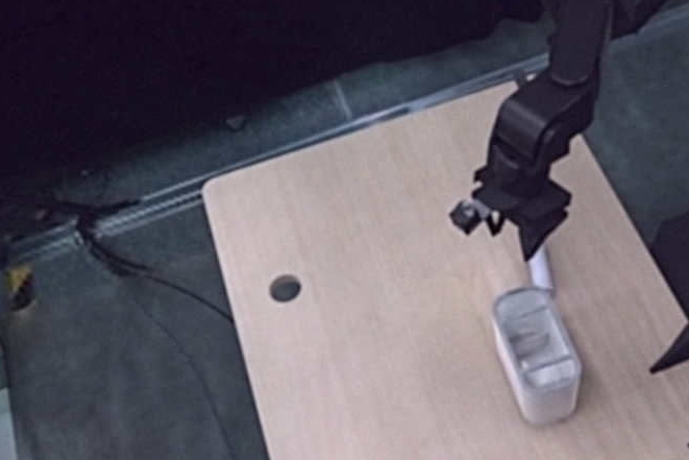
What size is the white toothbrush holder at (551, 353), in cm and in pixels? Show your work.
Actual span ≈ 18.0 cm
Edge pixels: (512, 290), (563, 418)
Span in the image = √((563 - 512)² + (418 - 290)²) = 138 px
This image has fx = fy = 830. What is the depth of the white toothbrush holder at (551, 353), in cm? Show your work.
Depth = focal length · actual span / span in the image = 830 · 18.0 / 138 = 108.3 cm
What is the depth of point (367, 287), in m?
1.230
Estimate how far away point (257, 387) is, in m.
1.167
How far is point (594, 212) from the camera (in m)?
1.260
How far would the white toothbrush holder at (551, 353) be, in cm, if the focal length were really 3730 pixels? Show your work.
Depth = focal length · actual span / span in the image = 3730 · 18.0 / 138 = 486.5 cm
